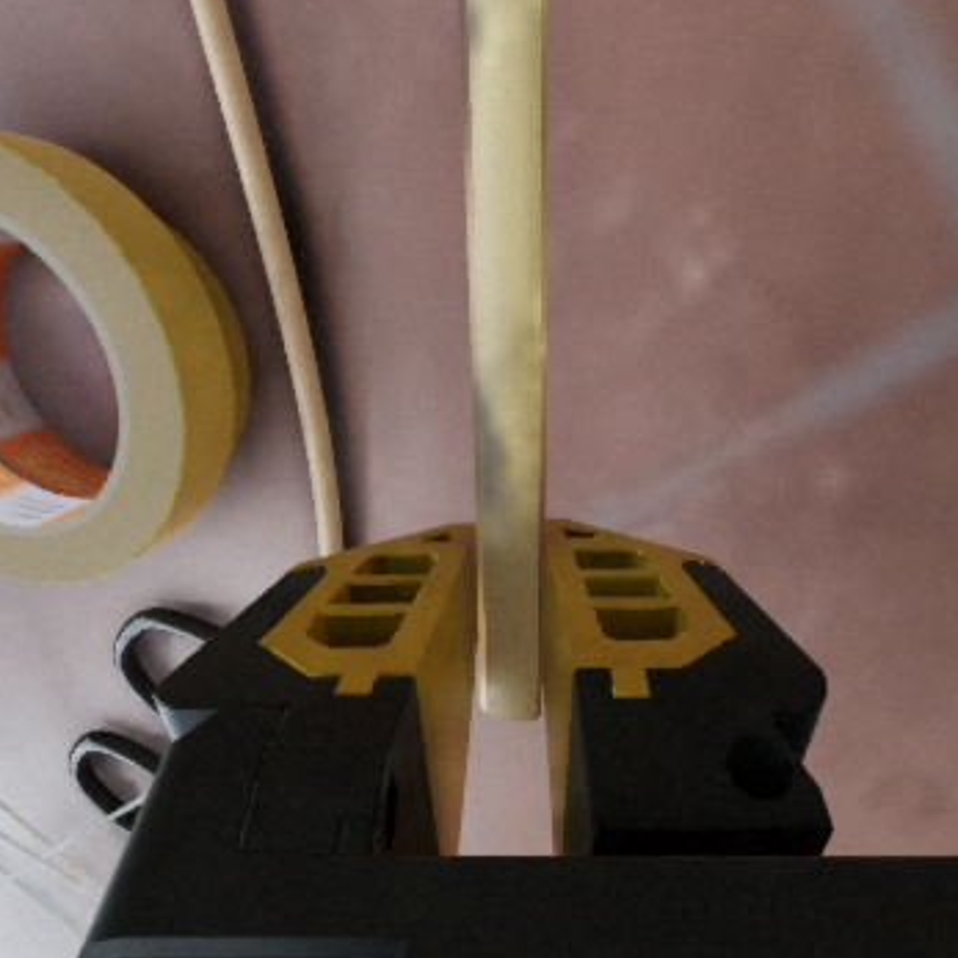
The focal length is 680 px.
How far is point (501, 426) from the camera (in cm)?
10.5
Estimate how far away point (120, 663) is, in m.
0.223
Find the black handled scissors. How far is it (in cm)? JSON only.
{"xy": [142, 691], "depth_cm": 22.6}
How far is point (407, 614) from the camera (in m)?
0.084
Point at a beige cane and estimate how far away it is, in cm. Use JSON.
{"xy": [318, 429], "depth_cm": 17.5}
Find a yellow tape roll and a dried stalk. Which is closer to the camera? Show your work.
Yellow tape roll: at (128, 271), depth ~ 14.1 cm
Dried stalk: at (487, 84), depth ~ 8.9 cm
Depths: 8.9 < 14.1
Answer: dried stalk
